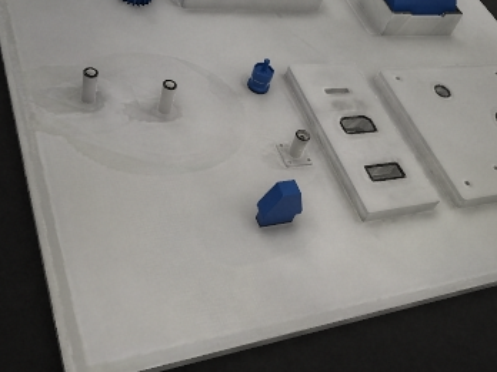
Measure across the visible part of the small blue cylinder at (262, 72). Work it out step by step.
True size ≈ 2.3 cm
Endpoints: (254, 94), (268, 59)
Size in the image = √((268 - 254)² + (94 - 59)²) = 38 px
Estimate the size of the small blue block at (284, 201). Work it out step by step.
True size ≈ 2.2 cm
Endpoints: (257, 206), (301, 199)
Size in the image = √((301 - 257)² + (206 - 199)²) = 45 px
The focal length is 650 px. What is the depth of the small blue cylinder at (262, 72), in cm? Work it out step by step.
Depth = focal length × true size / size in the image = 650 × 2.3 / 38 = 39.3 cm
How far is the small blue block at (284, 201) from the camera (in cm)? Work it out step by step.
Depth = focal length × true size / size in the image = 650 × 2.2 / 45 = 31.8 cm
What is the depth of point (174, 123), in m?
0.35
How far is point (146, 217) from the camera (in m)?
0.31
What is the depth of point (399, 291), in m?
0.33
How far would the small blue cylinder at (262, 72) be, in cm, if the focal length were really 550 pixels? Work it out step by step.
Depth = focal length × true size / size in the image = 550 × 2.3 / 38 = 33.3 cm
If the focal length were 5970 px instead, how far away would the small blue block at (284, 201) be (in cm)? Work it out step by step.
Depth = focal length × true size / size in the image = 5970 × 2.2 / 45 = 291.9 cm
